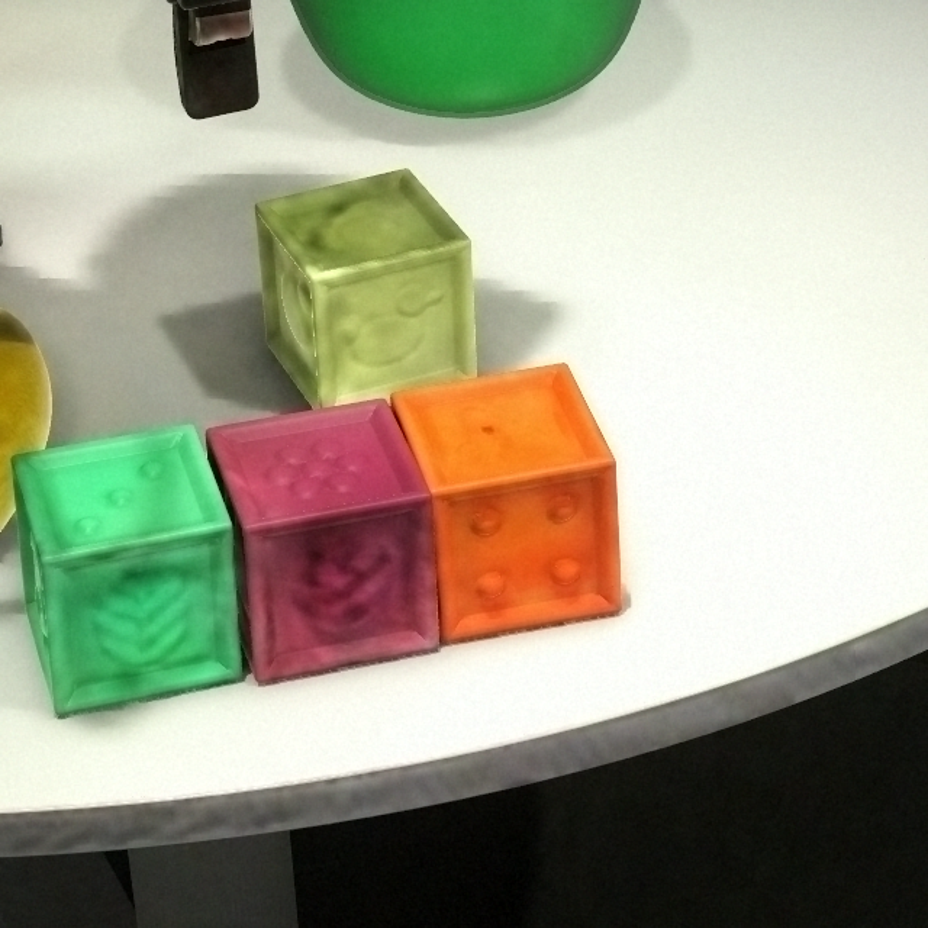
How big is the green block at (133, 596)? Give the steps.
Real size ≈ 7.5 cm
Opposite edges: (107, 439), (151, 697)
Size in the image = √((151 - 107)² + (697 - 439)²) = 262 px
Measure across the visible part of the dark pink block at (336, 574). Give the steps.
Real size ≈ 7.5 cm
Opposite edges: (307, 410), (353, 665)
Size in the image = √((353 - 307)² + (665 - 410)²) = 259 px
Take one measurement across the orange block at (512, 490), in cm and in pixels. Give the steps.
Real size ≈ 7.5 cm
Opposite edges: (492, 374), (537, 626)
Size in the image = √((537 - 492)² + (626 - 374)²) = 256 px
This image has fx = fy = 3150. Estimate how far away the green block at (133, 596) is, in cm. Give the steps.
Depth = focal length × real size / size in the image = 3150 × 7.5 / 262 = 90.2 cm
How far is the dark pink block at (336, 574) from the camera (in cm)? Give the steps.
Depth = focal length × real size / size in the image = 3150 × 7.5 / 259 = 91.2 cm
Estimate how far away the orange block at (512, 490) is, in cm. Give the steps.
Depth = focal length × real size / size in the image = 3150 × 7.5 / 256 = 92.3 cm
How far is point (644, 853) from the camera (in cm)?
194.7
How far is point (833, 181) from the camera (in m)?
1.119
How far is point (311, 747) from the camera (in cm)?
86.4
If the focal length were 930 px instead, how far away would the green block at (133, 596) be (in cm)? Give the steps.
Depth = focal length × real size / size in the image = 930 × 7.5 / 262 = 26.6 cm
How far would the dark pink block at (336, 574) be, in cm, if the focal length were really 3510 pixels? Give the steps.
Depth = focal length × real size / size in the image = 3510 × 7.5 / 259 = 101.6 cm
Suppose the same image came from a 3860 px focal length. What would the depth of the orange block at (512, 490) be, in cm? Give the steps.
Depth = focal length × real size / size in the image = 3860 × 7.5 / 256 = 113.1 cm
